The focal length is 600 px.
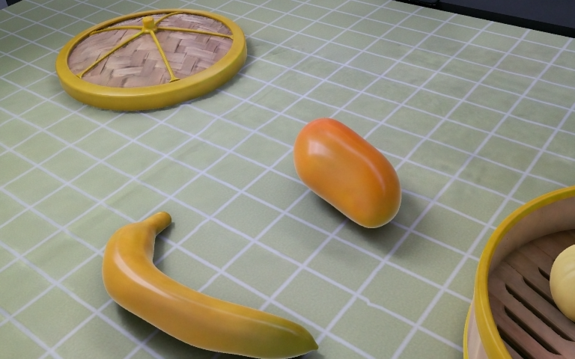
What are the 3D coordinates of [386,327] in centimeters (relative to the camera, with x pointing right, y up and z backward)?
(6.6, -9.9, -40.3)

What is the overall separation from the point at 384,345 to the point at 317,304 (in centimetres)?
5.5

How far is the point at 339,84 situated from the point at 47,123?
0.308m

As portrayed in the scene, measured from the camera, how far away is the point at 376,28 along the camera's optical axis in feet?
2.448

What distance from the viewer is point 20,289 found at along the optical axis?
44.9 centimetres

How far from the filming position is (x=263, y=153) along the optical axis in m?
0.561

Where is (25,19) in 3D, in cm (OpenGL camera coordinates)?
(-36.2, 22.1, -83.7)

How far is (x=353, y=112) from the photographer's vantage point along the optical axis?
60.5 cm

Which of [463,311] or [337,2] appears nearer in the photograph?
[463,311]

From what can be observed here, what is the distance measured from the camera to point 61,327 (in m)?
0.420

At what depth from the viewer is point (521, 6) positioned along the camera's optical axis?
76.6 cm

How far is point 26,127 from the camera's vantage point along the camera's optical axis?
62.3 centimetres

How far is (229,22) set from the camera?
745 mm

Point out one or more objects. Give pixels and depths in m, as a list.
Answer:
- yellow rimmed steamer lid (186, 66): 0.653 m
- yellow banana (194, 325): 0.377 m
- orange mango (336, 176): 0.458 m

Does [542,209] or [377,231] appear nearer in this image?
[542,209]

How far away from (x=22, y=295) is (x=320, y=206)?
23.7 centimetres

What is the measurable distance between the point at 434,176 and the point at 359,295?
14.7cm

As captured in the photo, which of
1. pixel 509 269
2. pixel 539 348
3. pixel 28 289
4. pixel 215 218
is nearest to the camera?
pixel 539 348
